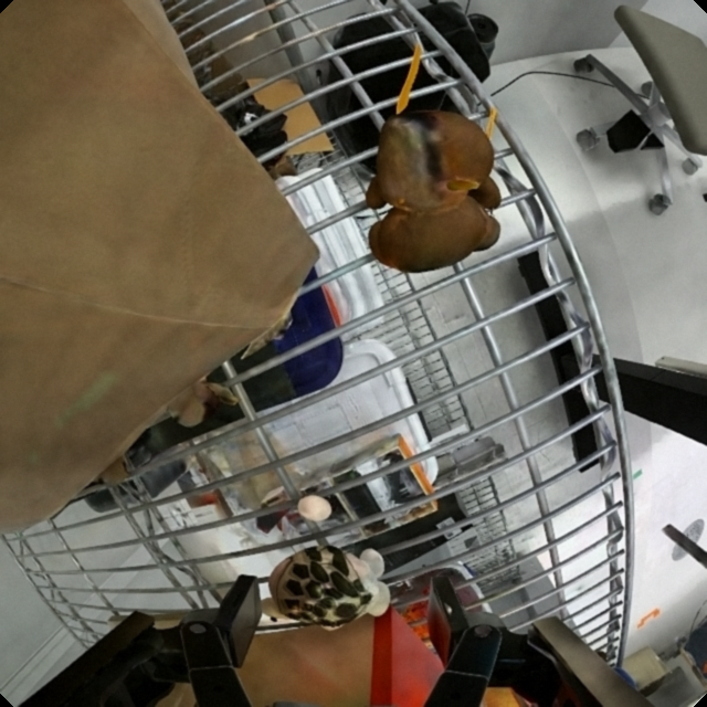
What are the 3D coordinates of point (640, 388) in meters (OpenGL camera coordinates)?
(0.489, -0.059, -0.429)

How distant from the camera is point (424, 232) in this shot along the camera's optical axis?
0.316ft

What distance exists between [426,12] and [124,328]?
0.741m

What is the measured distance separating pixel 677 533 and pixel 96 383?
23.73 inches

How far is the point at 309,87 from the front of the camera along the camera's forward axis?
0.522 meters

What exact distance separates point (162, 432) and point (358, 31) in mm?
801

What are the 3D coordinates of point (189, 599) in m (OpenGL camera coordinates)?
(-0.106, -0.159, -0.160)

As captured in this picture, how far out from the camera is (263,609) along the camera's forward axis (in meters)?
0.119

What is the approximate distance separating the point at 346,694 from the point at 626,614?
0.198 m

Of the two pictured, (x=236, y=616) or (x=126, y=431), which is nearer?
(x=236, y=616)

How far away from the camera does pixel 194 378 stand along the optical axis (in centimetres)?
12.6

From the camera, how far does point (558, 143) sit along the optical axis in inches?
29.12

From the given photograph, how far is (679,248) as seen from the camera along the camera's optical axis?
72.7 cm

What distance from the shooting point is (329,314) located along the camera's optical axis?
1.572 feet

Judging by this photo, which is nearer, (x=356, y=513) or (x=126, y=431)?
(x=126, y=431)

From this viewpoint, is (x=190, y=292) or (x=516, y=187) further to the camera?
(x=516, y=187)

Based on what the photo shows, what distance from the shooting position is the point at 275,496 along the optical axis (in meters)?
0.527
